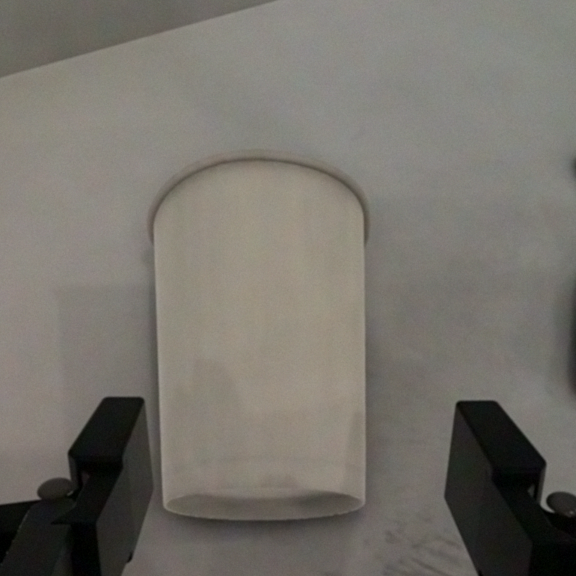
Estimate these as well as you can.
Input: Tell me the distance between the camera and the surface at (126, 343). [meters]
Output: It's about 0.201 m away.
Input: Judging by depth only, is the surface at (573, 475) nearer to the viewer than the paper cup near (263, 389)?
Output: Nope.
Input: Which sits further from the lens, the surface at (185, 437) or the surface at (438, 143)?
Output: The surface at (438, 143) sits farther back.
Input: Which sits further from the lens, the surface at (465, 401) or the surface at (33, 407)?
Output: The surface at (33, 407) is the farther one.
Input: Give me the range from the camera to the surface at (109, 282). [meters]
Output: About 0.213 m from the camera.
